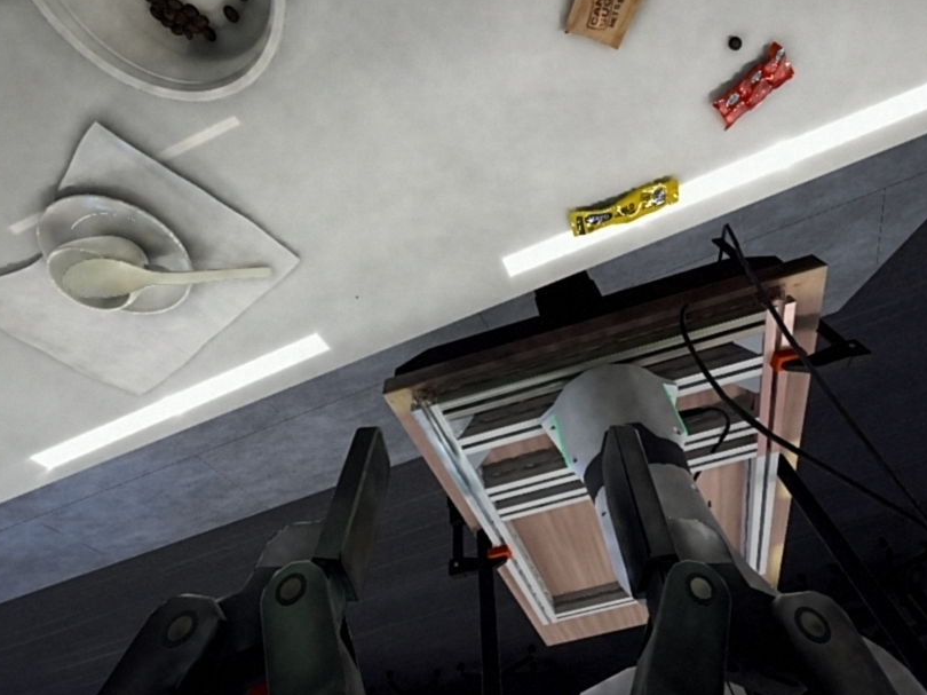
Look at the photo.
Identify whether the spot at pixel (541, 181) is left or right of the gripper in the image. Should be right.
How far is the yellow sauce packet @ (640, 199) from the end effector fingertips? I'd put it at 13.6 in.
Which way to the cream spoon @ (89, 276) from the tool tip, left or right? Left, I think.
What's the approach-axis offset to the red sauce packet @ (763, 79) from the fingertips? About 12.6 in.
